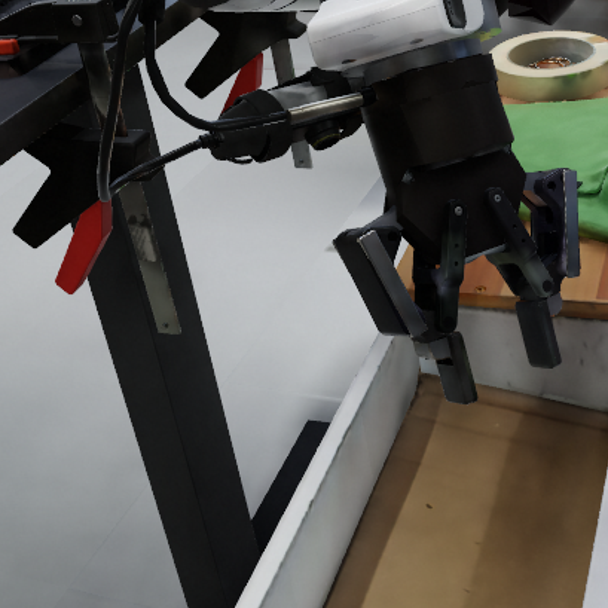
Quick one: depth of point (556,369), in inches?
26.6 inches
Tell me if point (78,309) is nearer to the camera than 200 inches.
Yes
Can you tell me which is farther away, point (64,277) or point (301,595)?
Point (64,277)
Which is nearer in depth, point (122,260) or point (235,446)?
Point (122,260)
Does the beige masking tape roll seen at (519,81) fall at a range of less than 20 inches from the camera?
No
